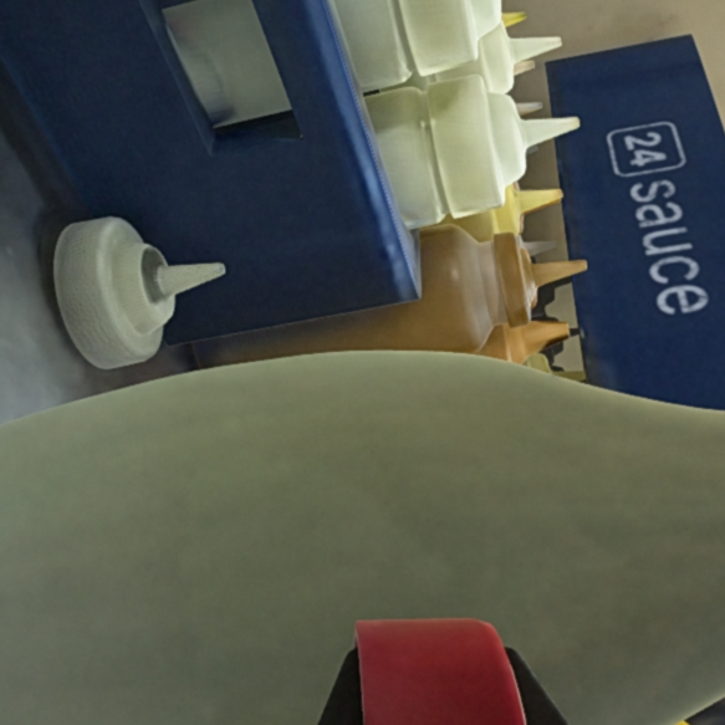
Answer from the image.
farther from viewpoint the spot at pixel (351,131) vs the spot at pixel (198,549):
spot at pixel (351,131)
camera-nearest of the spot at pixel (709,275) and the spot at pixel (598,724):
spot at pixel (598,724)
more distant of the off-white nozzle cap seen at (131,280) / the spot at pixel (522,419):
off-white nozzle cap seen at (131,280)
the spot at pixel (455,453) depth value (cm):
16.4
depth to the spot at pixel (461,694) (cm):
8.0
